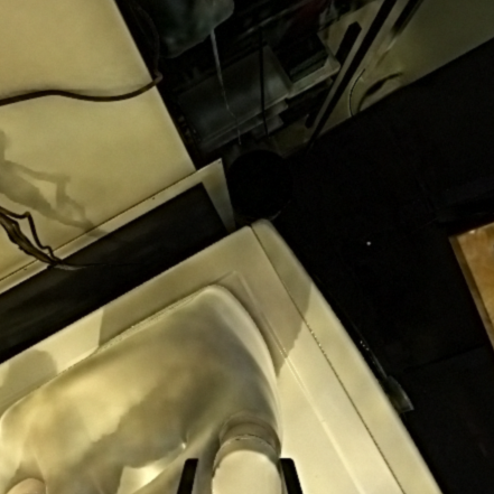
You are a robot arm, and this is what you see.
Prompt: Would the hand remain short of point (132, 177) following a 4.6 in forward move along its axis?
(A) No (B) Yes
Response: B

Prompt: Relative to my gripper, is point (132, 177) on the left or the right?
(A) right (B) left
Response: B

Prompt: In the wrist camera, up or down from the end effector centerline, how far is point (132, 177)?
(A) down by 8 in (B) up by 8 in
Response: B

